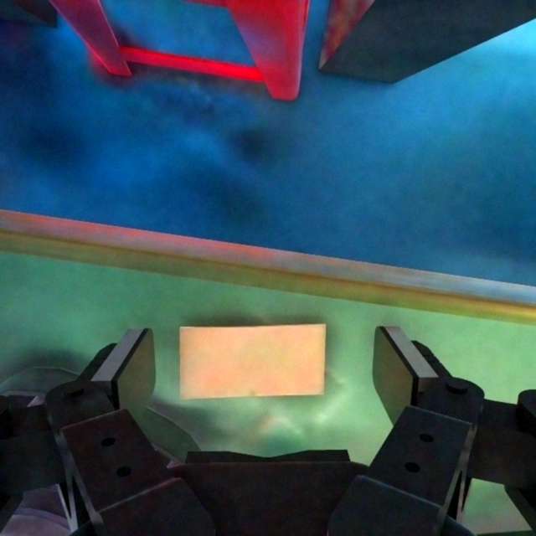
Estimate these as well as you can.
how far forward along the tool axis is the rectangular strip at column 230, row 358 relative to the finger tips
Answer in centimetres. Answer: 0.5 centimetres ahead.
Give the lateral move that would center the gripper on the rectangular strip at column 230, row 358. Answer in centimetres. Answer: 1.2 centimetres left or so.
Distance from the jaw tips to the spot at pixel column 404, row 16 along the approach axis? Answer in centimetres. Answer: It's 35.8 centimetres.
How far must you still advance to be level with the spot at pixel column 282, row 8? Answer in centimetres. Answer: 35.1 centimetres.
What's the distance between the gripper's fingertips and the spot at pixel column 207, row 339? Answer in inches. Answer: About 0.8 inches straight-line.
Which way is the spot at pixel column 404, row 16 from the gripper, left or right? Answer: I'd say right.
